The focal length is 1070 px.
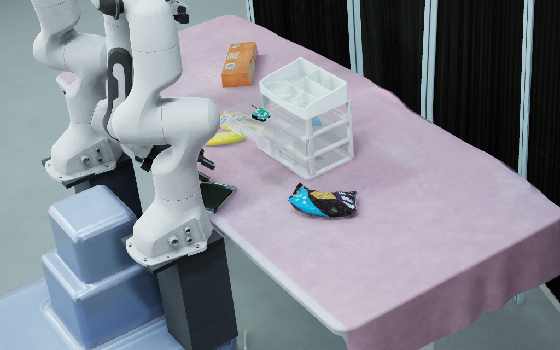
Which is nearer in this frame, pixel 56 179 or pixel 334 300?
pixel 334 300

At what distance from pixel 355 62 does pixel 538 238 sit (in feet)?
5.00

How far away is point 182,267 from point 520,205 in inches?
34.17

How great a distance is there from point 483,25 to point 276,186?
0.85 metres

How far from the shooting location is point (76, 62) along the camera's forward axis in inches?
111.84

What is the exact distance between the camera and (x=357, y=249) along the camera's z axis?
2613 millimetres

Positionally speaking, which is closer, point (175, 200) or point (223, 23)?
point (175, 200)

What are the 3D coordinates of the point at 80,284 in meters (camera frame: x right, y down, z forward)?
(-0.526, 0.290, 2.821)

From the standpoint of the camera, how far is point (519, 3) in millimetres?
2987

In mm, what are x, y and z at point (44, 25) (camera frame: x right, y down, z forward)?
(-613, -388, 2782)

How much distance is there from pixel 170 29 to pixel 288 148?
0.61 m

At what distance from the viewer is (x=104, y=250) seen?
2.79 m

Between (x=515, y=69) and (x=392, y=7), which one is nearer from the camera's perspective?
(x=515, y=69)

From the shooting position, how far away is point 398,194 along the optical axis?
278.9cm

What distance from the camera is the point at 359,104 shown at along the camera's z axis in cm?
320.1

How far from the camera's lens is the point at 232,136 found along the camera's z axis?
306.7cm

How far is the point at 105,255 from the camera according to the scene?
2.80 meters
